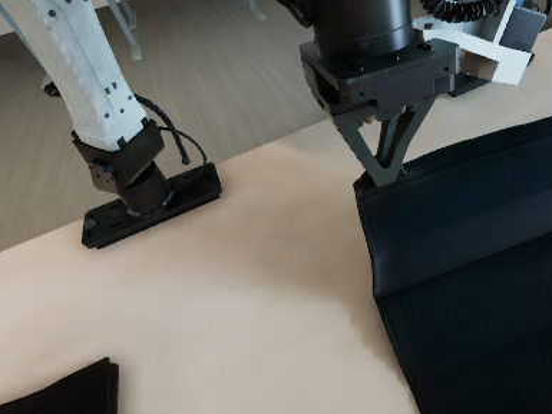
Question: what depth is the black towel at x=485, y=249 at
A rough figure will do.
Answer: About 34 centimetres

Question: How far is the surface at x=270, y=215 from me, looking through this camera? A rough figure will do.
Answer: About 49 centimetres

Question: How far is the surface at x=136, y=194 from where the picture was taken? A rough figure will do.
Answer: About 48 centimetres

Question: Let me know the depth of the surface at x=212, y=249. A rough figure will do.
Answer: About 48 centimetres

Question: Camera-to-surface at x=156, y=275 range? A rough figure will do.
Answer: About 47 centimetres

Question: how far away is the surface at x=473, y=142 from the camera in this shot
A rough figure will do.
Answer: About 25 centimetres

